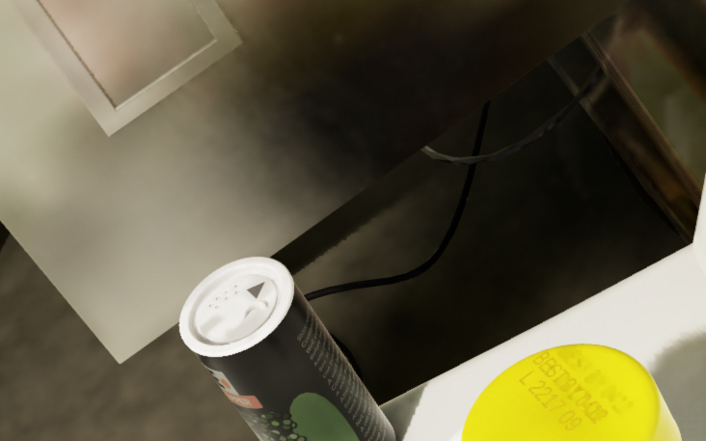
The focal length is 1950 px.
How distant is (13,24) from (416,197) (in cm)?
62.4

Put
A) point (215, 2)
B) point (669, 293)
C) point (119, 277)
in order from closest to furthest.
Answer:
point (669, 293) → point (215, 2) → point (119, 277)

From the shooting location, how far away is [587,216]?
202.7 cm

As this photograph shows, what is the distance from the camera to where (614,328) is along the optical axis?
2.274ft

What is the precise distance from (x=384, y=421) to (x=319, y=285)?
143.4 centimetres

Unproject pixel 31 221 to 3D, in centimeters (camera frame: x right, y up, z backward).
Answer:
(-29.2, -0.1, -177.6)

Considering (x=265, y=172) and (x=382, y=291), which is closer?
(x=265, y=172)

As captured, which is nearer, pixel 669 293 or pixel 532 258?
pixel 669 293

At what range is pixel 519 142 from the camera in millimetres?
2091

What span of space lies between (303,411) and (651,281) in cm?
13.7

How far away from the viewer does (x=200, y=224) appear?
1.860m

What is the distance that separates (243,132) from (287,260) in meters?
0.374

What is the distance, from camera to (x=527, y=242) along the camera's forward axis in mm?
2040

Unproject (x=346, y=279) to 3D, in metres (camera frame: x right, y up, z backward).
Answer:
(-0.007, -0.064, -2.118)

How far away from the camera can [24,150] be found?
173.4cm

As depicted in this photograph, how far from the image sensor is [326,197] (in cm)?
190.9

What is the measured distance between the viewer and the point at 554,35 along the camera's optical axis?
1.927 metres
